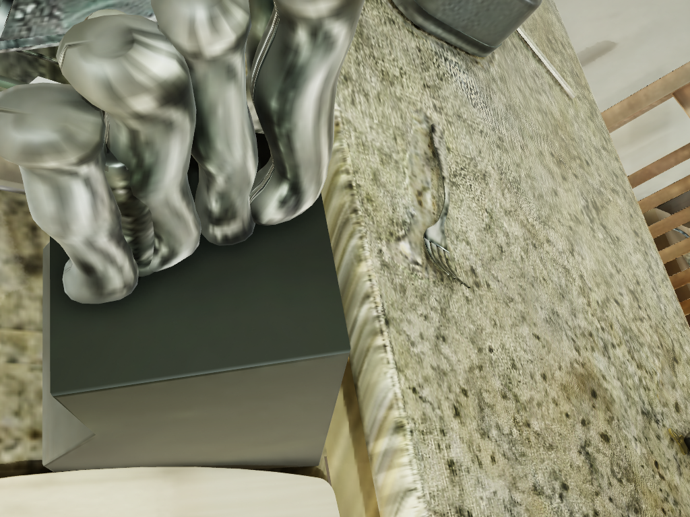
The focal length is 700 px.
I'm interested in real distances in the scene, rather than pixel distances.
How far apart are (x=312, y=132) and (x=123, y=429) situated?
173mm

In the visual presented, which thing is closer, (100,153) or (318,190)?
(100,153)

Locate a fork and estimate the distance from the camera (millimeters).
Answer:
(435, 240), 526 millimeters

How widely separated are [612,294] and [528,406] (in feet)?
0.741

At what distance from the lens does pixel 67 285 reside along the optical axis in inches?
10.68

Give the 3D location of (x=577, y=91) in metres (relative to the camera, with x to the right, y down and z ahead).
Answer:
(0.287, -0.207, 0.871)

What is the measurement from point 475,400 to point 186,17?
0.365 metres

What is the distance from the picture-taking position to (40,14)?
0.407m

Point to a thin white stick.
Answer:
[567, 87]

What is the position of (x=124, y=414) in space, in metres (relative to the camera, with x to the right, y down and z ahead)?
(-0.094, 0.067, 0.301)

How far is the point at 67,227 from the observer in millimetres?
219

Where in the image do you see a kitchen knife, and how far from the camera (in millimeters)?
[37, 130], 176 millimeters

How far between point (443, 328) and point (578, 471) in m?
0.153

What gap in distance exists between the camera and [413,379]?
448 mm

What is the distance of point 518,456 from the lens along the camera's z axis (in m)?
0.482

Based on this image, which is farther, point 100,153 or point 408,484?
point 408,484

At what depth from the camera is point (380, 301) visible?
460mm

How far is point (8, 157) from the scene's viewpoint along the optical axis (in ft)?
0.585

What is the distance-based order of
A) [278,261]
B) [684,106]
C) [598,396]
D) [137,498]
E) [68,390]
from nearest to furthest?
[68,390] → [278,261] → [137,498] → [598,396] → [684,106]

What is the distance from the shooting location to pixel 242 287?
0.288m
